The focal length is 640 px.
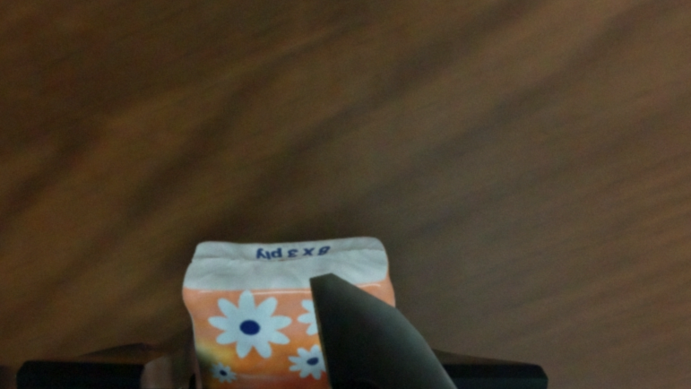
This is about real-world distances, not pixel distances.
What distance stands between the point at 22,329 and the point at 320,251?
0.104 metres

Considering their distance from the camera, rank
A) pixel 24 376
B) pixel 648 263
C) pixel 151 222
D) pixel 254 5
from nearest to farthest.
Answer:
1. pixel 24 376
2. pixel 254 5
3. pixel 151 222
4. pixel 648 263

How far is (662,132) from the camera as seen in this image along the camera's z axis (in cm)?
17.6

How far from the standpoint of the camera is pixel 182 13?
150 millimetres

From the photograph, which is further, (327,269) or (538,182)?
(538,182)

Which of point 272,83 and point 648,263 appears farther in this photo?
point 648,263

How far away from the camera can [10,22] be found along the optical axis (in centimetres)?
14.7

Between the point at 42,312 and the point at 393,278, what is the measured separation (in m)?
0.108

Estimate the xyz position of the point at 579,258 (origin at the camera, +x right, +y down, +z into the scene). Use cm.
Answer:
(7.0, 1.9, 19.5)

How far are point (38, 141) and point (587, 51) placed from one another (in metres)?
0.141

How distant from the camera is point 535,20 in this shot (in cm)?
15.7

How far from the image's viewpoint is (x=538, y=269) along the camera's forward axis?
196 mm

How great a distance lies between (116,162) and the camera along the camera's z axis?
6.59 inches

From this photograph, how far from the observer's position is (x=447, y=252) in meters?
0.190

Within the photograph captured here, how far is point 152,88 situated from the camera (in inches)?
6.22

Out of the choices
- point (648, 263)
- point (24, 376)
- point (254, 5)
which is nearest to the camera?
point (24, 376)

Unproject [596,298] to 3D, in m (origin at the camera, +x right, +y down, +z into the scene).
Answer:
(0.078, 0.033, 0.204)

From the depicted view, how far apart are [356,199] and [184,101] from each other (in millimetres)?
54

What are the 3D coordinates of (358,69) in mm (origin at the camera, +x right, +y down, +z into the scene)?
(3, -31, 160)

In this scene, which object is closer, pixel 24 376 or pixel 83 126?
pixel 24 376

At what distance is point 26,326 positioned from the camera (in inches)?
7.59

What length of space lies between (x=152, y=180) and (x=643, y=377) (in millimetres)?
177

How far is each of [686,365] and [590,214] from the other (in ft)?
0.254
